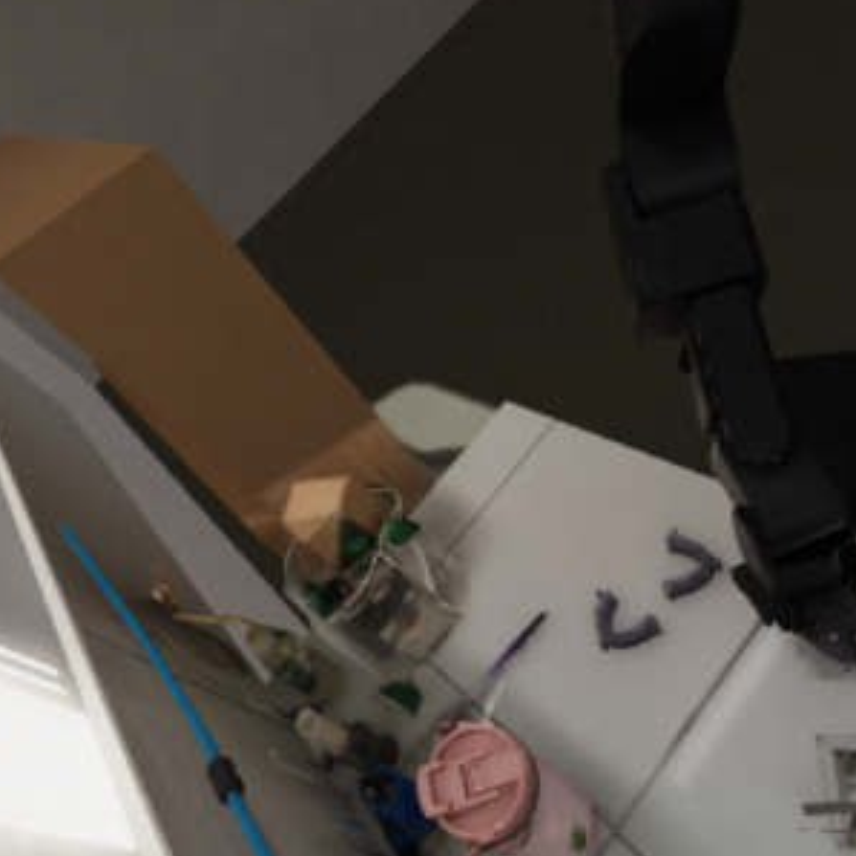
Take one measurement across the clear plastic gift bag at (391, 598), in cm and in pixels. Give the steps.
Actual span ≈ 16.8 cm
Edge pixels: (329, 646), (427, 572)
Span in pixels = √((427 - 329)² + (646 - 572)²) = 123 px
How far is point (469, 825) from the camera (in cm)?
51.1
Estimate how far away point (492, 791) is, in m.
0.51
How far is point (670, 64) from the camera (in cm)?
49.1
